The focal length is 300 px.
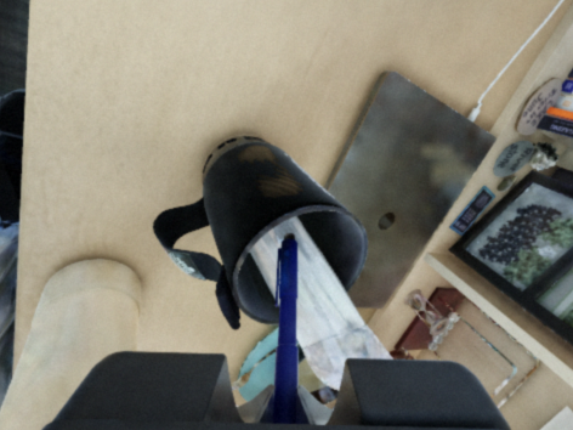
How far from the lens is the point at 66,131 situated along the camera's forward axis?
266 millimetres

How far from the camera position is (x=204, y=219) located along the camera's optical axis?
0.29 m

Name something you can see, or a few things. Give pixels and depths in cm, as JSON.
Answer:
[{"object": "pen", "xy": [283, 409], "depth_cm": 13.4}, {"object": "black mug", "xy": [240, 165], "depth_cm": 24.5}, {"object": "pale book", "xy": [566, 101], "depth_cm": 44.1}, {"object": "laptop", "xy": [393, 192], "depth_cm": 42.9}]

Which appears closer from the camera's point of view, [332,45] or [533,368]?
[332,45]

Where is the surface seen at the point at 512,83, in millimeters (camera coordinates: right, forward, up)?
(336, 433, 196)

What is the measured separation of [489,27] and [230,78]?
340 millimetres

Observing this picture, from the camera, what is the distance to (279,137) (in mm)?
343

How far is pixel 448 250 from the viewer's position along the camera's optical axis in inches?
22.33

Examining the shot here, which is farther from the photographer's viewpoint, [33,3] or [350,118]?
[350,118]

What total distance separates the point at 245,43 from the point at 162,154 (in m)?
0.14

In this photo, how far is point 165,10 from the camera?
24.7cm

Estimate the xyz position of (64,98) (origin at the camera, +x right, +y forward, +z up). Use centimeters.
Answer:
(-18.8, 25.4, 9.9)

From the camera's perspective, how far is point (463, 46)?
370mm

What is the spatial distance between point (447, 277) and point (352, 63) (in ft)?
1.25

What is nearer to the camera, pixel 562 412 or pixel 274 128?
pixel 274 128

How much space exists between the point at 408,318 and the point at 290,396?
0.59m

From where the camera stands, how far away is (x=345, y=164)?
37.3 cm

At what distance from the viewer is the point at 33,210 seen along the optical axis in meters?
0.29
